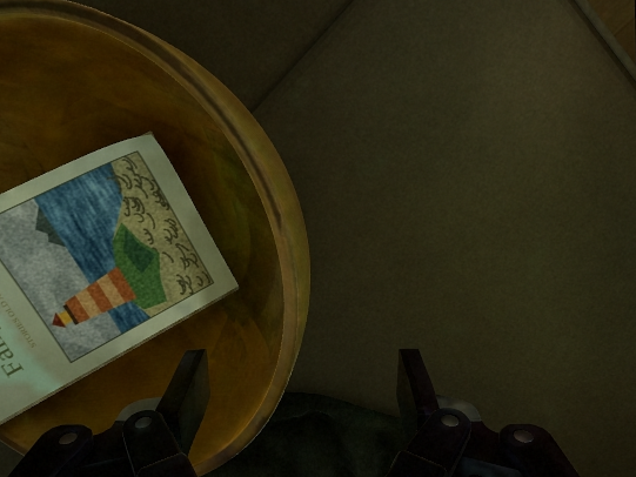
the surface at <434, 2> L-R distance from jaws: 0.08m to the right
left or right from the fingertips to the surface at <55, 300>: Left
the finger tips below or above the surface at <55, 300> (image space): Below
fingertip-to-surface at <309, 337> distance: 0.22m
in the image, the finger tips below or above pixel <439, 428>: Above
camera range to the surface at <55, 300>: 0.32m
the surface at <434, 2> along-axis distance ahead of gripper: 0.20m
